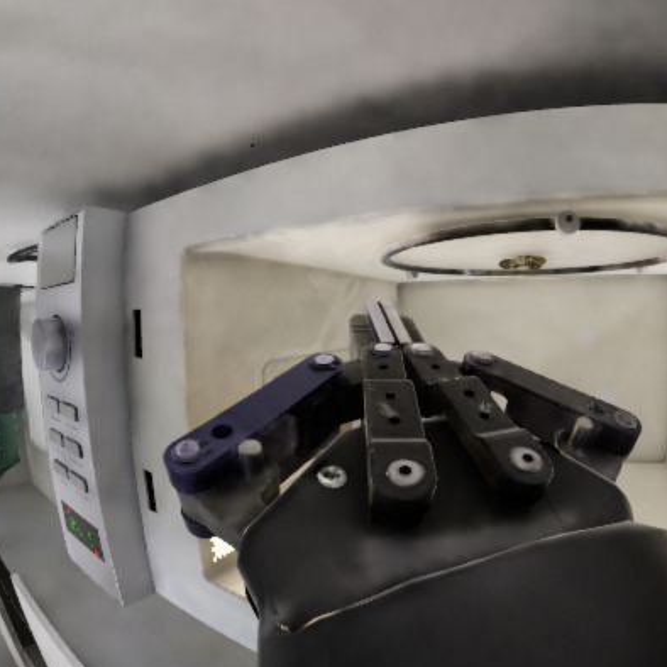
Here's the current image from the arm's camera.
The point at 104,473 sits 18.9 cm from the camera.
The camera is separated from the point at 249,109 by 12.7 cm.
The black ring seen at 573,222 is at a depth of 11.2 cm.
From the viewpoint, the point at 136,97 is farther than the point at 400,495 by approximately 4.3 cm.
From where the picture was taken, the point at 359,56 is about 9.8 cm away.
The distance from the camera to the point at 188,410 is 18.1 cm.
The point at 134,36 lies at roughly 7.6 cm from the camera.
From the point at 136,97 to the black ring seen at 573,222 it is 14.8 cm.
